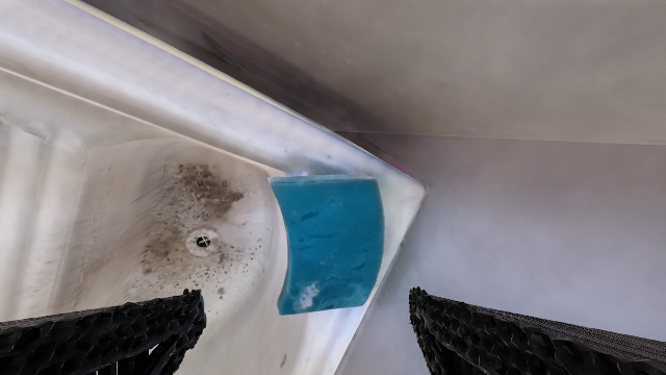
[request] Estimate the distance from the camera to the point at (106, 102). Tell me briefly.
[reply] Estimated at 4.4 in.
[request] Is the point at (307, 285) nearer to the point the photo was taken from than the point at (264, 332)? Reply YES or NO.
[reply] YES
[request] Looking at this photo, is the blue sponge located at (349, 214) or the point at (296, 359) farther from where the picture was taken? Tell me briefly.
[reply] The point at (296, 359), it's more distant.
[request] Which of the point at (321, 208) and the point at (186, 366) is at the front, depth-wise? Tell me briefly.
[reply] That would be the point at (321, 208).
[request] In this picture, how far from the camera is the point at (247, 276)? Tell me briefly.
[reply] I'd say 16.5 in.
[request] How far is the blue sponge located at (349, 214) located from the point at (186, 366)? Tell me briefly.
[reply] The distance is about 18.2 in.
